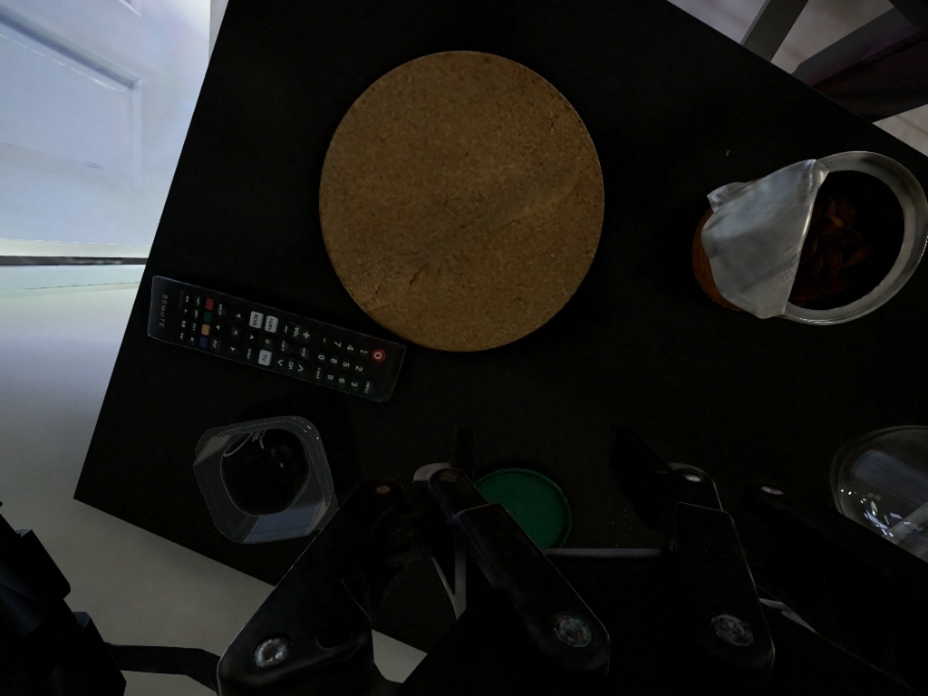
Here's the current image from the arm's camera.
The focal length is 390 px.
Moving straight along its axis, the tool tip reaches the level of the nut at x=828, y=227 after 0.078 m.
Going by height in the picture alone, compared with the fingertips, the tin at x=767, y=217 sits higher.
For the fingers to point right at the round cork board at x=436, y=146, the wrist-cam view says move up.
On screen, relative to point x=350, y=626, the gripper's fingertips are higher.
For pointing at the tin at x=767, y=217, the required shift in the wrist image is up.
